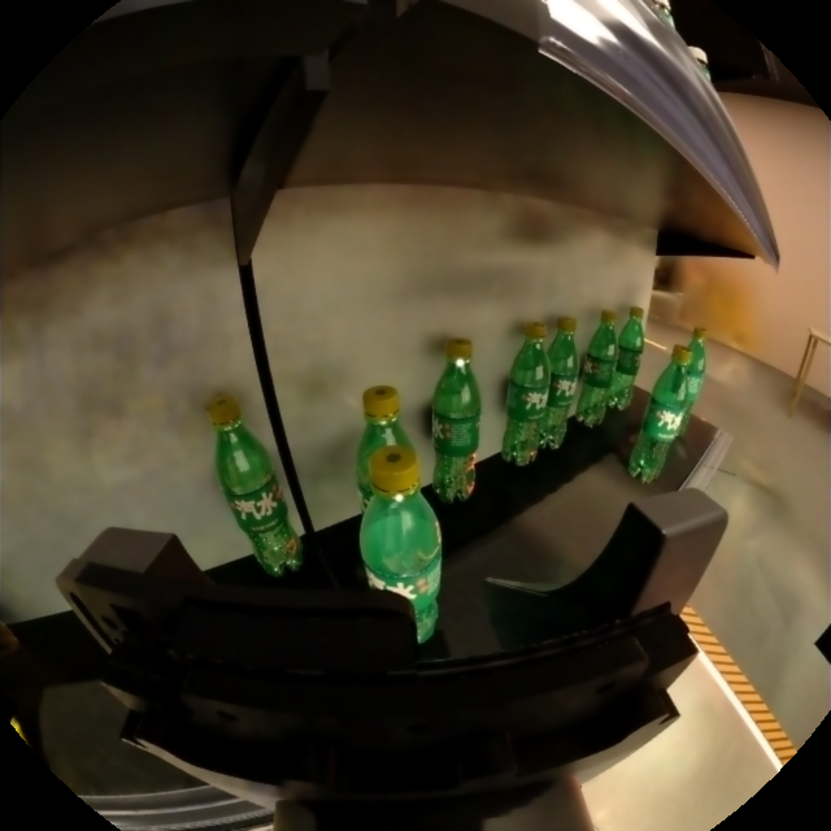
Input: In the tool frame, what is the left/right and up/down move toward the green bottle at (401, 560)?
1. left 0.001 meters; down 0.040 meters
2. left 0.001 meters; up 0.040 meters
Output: 1
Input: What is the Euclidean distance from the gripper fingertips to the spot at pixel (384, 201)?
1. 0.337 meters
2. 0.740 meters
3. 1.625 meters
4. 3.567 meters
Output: 1
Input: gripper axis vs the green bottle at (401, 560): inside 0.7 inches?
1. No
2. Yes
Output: 1
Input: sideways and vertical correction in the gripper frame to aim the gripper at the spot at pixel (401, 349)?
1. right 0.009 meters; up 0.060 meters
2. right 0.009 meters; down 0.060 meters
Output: 1
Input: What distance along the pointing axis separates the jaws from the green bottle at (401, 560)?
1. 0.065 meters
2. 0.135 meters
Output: 1
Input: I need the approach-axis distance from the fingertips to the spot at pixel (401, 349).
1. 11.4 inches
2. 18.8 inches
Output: 1
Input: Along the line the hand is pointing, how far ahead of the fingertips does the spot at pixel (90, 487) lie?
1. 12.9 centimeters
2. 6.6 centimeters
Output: 1
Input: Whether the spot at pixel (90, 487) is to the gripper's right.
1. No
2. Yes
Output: 1
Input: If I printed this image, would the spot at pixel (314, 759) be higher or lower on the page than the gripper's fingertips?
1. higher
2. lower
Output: 2
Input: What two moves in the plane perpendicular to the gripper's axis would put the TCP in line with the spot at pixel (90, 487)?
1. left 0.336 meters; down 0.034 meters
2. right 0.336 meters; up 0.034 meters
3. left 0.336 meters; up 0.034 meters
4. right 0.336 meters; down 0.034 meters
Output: 1
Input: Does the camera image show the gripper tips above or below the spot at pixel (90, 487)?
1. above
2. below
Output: 2
